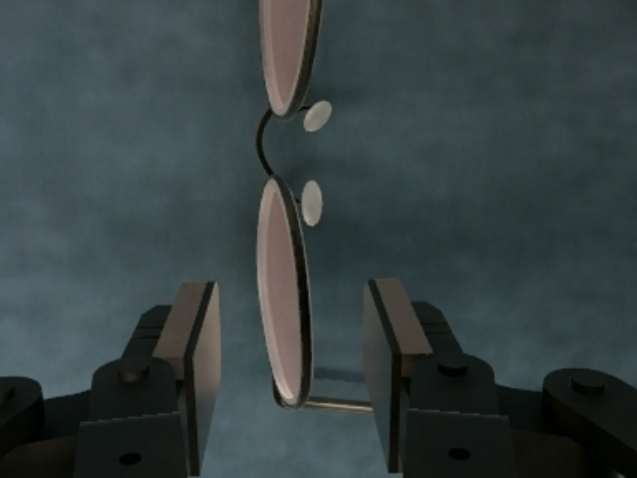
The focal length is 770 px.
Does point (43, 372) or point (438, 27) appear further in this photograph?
point (43, 372)

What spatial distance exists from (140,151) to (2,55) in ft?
0.131

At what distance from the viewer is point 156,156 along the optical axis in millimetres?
195

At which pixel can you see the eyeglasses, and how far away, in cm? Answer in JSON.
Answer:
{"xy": [286, 337], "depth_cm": 17.0}

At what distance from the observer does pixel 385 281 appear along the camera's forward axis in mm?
154

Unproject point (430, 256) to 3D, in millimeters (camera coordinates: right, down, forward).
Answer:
(30, 5, 207)

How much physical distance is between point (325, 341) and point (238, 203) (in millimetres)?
46

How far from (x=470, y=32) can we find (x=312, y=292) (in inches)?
3.06

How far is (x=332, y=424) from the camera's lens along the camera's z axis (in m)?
0.221

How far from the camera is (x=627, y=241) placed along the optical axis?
0.208 m

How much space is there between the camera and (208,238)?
203 millimetres

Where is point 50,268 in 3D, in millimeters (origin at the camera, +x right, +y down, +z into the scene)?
(-71, 8, 203)

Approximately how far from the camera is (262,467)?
22.5 centimetres

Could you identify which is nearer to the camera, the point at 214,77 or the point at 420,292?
the point at 214,77

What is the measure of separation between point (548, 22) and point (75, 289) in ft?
0.455

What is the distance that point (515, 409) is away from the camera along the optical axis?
0.378 ft

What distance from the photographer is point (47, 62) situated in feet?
0.613
